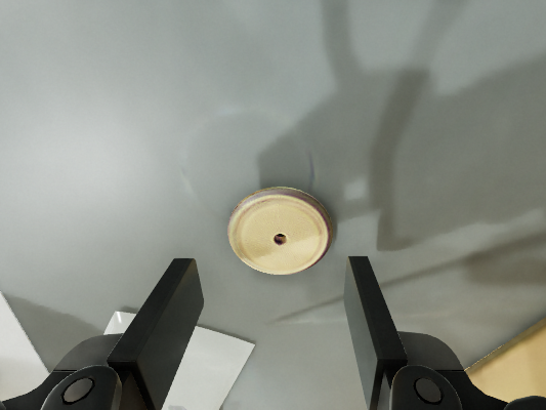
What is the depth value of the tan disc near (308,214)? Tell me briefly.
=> The tan disc near (308,214) is at a depth of 9.9 cm.
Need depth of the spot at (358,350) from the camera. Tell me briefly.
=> Relative to the camera, the spot at (358,350) sits at a depth of 7.6 cm.
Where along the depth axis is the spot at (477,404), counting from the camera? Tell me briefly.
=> The spot at (477,404) is at a depth of 5.0 cm.
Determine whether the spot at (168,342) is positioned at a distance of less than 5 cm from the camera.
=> No.
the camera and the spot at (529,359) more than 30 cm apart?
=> No.
